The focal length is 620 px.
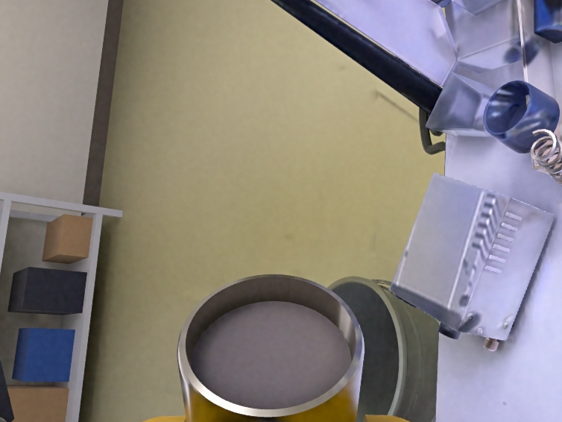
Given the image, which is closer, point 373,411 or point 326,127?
point 373,411

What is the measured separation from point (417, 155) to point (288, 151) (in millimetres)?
590

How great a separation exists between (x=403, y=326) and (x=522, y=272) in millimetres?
767

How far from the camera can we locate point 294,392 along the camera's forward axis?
0.226ft

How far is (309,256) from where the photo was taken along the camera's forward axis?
1.793m

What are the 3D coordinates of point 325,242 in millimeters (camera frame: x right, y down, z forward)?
(124, 88, 1739)

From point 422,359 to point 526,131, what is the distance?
826 mm

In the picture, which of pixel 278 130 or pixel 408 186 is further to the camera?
pixel 278 130

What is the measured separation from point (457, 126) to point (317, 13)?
101mm

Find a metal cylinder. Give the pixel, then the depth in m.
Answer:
(297, 392), 0.069 m

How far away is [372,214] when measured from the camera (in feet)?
5.200

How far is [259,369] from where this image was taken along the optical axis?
0.234ft

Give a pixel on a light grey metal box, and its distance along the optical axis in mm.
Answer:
(461,256), 306 mm

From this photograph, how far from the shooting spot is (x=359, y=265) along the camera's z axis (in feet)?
5.239

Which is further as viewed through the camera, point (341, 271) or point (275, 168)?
point (275, 168)

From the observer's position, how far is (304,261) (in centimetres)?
181.2

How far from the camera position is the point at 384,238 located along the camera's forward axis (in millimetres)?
1532

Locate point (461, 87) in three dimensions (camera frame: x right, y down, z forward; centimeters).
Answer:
(10.1, -6.9, 34.3)

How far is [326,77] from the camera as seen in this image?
6.109 ft
